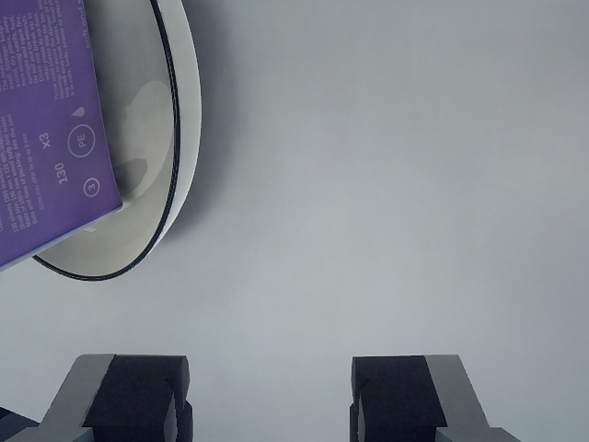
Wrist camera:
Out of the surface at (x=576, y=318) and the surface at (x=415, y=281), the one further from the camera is the surface at (x=415, y=281).
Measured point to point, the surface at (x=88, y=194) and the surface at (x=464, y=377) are 20.9 cm apart.
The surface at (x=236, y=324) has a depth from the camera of 28.4 cm.
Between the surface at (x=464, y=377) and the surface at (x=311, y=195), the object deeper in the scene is the surface at (x=311, y=195).
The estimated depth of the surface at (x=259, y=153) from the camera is 24.3 cm.
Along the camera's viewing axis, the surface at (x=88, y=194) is 26.0 cm out.
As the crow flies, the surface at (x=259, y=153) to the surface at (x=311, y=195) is 2.7 cm.
